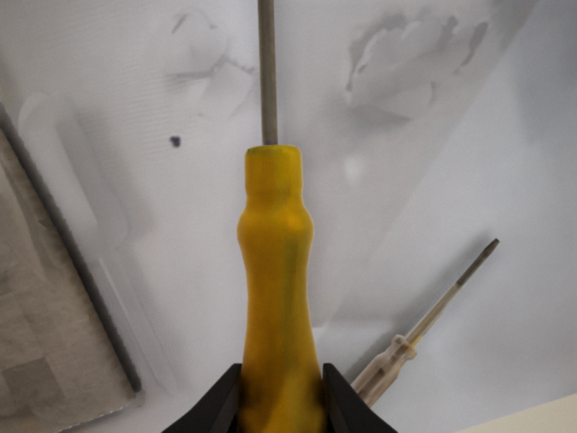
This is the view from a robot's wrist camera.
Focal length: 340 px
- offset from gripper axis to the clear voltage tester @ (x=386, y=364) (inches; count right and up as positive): 1.7, -0.5
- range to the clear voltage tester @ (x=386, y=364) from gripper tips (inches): 1.9
